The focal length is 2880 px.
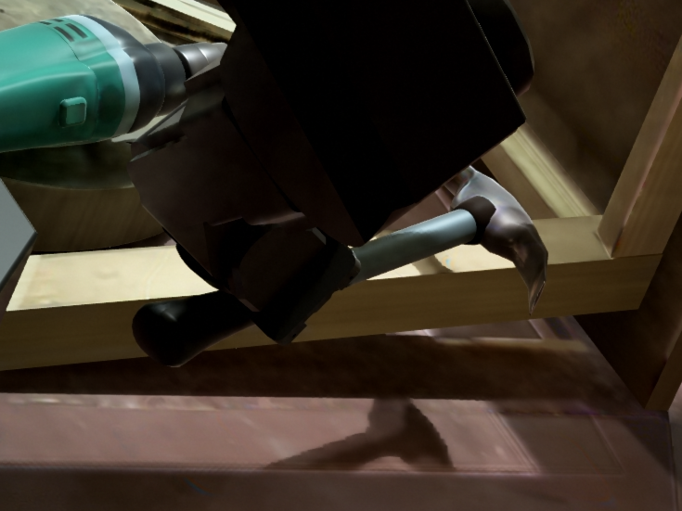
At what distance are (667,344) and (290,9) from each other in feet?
2.790

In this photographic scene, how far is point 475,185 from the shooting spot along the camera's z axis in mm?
1826

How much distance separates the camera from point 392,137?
1187 mm

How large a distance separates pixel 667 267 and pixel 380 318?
0.727ft

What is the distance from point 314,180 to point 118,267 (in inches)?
21.69

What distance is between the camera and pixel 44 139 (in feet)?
5.814

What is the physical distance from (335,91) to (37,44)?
64.0 cm

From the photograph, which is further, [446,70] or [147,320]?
[147,320]

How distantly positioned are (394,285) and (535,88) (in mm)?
289

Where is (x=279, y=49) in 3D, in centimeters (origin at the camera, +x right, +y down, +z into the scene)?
(-2.5, -8.4, 117.3)

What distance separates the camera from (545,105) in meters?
2.065

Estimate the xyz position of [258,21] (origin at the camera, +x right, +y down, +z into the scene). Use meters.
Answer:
(-0.034, -0.095, 1.168)

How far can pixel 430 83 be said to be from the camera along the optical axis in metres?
1.191

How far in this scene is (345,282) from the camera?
1.594 m

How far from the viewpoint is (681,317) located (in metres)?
1.946

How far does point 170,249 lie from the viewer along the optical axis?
5.863 feet

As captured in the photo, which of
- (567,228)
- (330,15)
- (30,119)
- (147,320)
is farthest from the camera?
(567,228)

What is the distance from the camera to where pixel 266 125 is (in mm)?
1228

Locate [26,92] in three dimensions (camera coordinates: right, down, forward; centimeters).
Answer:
(-19.1, -9.9, 175.0)

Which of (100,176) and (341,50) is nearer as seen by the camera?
(341,50)

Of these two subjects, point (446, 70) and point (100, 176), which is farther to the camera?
point (100, 176)

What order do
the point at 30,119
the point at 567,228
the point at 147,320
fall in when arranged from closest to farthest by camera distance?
the point at 147,320
the point at 30,119
the point at 567,228

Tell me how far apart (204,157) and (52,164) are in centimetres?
51.0
